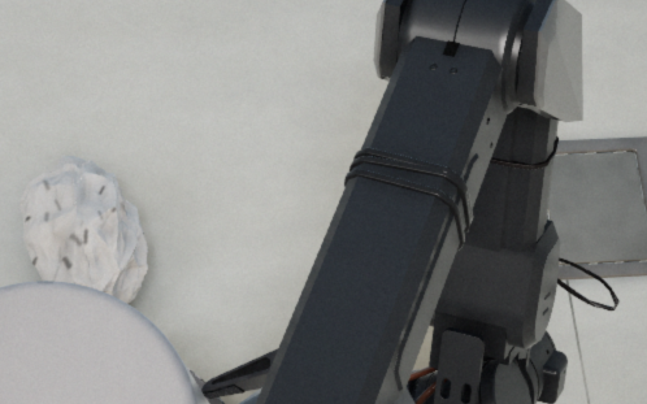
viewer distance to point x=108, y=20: 1.47 m.
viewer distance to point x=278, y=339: 1.37 m.
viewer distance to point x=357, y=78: 1.47 m.
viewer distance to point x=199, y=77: 1.46 m.
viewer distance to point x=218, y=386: 1.17 m.
